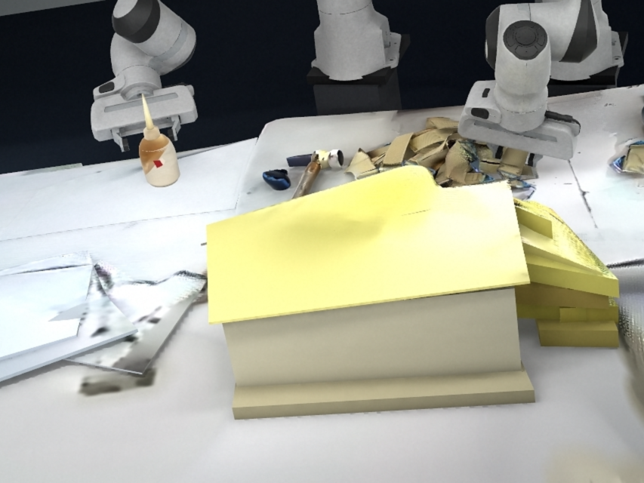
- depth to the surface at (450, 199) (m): 1.96
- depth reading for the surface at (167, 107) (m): 2.50
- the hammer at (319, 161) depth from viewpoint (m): 2.40
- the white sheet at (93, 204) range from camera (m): 2.44
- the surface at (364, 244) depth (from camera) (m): 1.91
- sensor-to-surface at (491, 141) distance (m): 2.27
